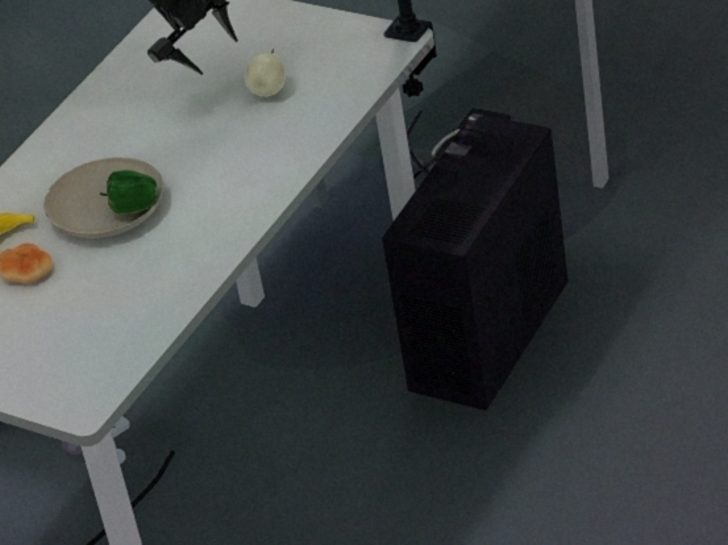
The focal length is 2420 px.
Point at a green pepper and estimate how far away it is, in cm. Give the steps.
Pixel: (142, 190)
Edge pixels: (128, 170), (128, 212)
Size in the image = 212 − 170 = 42 px
True size ≈ 7.8 cm
Distance from the camera = focal length × true size / size in the image = 2420 × 7.8 / 42 = 449.4 cm
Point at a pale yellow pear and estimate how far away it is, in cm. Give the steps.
Pixel: (270, 75)
Edge pixels: (256, 56), (275, 94)
Size in the image = √((275 − 256)² + (94 − 56)²) = 42 px
True size ≈ 7.8 cm
Distance from the camera = focal length × true size / size in the image = 2420 × 7.8 / 42 = 449.4 cm
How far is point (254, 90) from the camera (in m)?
4.51
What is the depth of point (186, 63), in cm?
446.1
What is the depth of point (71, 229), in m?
4.32
